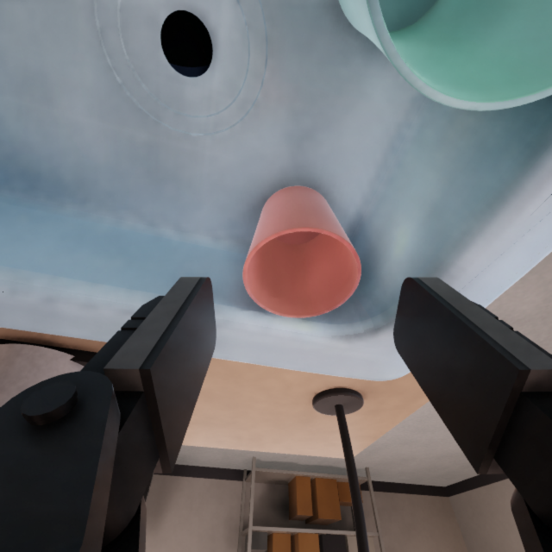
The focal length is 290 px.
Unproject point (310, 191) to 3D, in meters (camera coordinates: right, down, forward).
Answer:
(0.015, -0.037, 0.125)

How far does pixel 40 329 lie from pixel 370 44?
16.5cm

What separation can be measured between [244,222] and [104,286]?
0.069 m

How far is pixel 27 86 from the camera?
0.106 m

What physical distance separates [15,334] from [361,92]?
397 millimetres

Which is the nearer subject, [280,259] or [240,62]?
[240,62]

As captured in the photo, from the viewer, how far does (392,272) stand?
11.9cm

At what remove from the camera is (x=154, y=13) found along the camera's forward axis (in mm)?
94

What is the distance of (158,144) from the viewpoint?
120 millimetres

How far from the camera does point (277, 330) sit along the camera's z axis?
0.391 ft

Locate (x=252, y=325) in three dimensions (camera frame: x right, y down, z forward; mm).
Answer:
(-10, 20, 117)

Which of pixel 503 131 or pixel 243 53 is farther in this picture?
pixel 243 53

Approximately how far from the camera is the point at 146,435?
4.2 centimetres

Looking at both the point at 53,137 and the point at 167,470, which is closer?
the point at 167,470

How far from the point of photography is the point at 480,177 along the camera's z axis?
0.280 ft

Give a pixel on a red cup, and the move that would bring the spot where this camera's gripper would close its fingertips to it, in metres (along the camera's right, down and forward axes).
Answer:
(323, 264), offset (0.014, -0.016, 0.058)

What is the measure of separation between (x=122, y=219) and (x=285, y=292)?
3.52 inches

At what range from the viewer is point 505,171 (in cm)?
7.9
